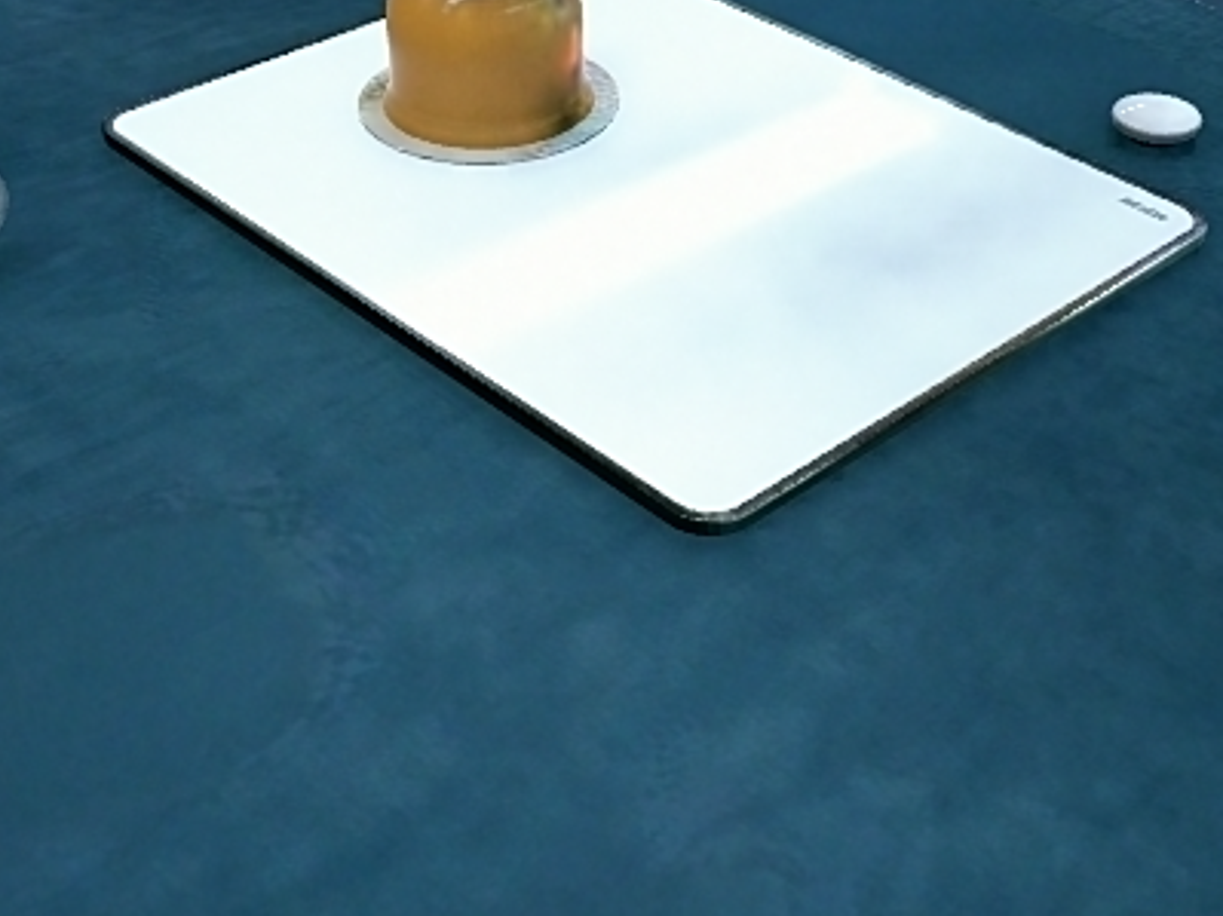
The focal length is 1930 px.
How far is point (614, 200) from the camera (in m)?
0.603
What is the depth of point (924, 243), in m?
0.583
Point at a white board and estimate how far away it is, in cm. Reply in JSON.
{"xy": [838, 197], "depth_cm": 60.5}
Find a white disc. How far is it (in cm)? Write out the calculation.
Location: (1178, 124)
Edge pixels: (1112, 121), (1201, 121)
Size in the image = 1201 − 1112 = 89 px
Physical size ≈ 2.9 cm
Distance = focal length × physical size / size in the image = 1930 × 2.9 / 89 = 62.9 cm
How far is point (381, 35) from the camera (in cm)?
69.8
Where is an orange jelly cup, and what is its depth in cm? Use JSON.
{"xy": [531, 99], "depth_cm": 62.4}
